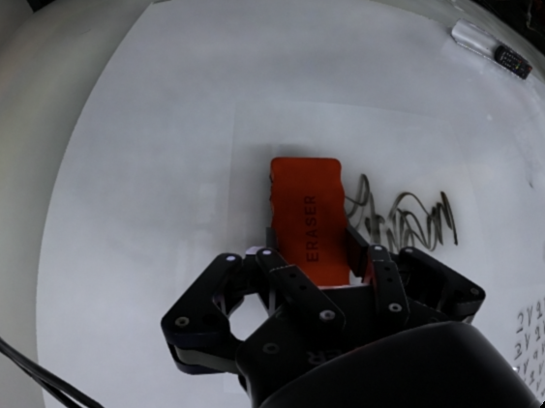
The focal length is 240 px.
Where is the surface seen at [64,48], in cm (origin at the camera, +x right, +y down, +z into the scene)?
(-49.1, -37.7, 33.1)

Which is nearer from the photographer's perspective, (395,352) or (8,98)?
(395,352)

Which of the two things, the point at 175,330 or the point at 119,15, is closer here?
the point at 175,330

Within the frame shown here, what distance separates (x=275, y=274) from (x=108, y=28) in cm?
60.8

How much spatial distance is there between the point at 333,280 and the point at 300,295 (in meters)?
0.078

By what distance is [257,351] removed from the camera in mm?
64

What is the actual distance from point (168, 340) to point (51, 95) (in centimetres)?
48.9

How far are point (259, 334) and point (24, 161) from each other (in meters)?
0.428

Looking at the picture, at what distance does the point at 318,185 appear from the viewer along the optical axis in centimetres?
17.3

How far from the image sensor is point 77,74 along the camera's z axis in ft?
0.948

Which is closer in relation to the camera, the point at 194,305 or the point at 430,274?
the point at 194,305

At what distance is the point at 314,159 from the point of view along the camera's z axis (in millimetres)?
180

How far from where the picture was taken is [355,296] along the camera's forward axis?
3.57 inches

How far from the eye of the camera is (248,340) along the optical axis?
0.069 meters

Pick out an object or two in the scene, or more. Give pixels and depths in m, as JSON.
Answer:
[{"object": "metal marker tray", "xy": [467, 37], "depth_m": 0.332}]

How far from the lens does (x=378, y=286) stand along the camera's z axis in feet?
0.282

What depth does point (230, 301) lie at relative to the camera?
0.383 feet

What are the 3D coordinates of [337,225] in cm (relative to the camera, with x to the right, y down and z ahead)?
(4.5, 1.5, 16.4)
